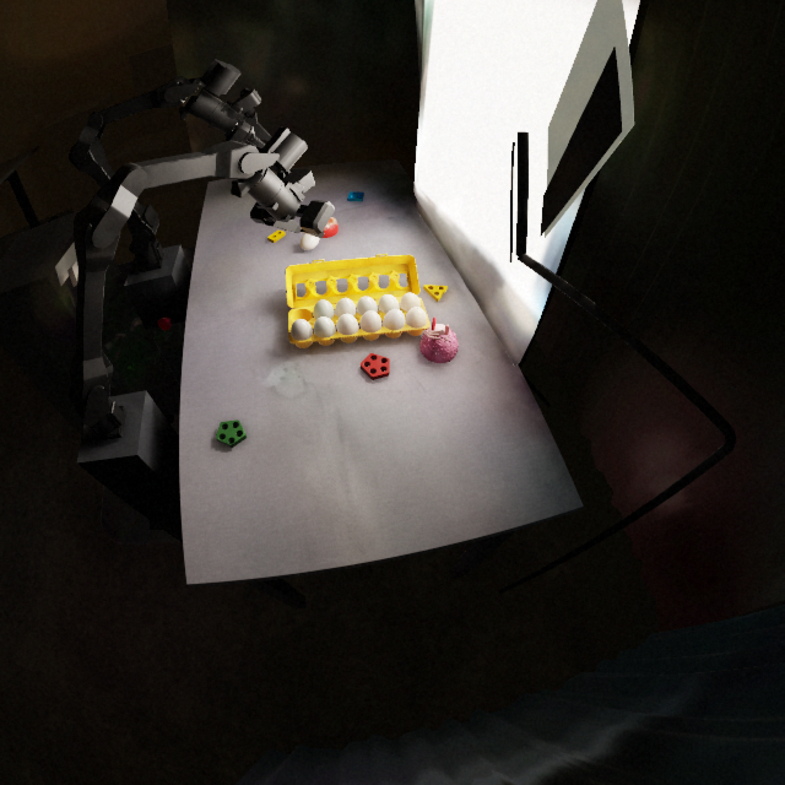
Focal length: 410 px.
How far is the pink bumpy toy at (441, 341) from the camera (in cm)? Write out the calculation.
Actual size: about 7.0 cm
Opposite edges: (429, 360), (450, 328)
Apparent size = sqrt((450 - 429)^2 + (360 - 328)^2) = 38 px
Depth = focal length * actual size / apparent size = 410 * 7.0 / 38 = 75.5 cm
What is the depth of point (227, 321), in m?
0.791
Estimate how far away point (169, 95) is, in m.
0.568
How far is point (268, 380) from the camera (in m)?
0.709
